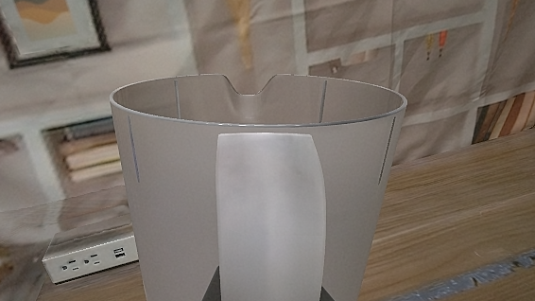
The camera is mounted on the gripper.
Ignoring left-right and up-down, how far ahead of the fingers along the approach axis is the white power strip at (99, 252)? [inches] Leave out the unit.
9.9
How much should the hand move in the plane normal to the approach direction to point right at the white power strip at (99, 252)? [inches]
left by 7.8, down by 9.4
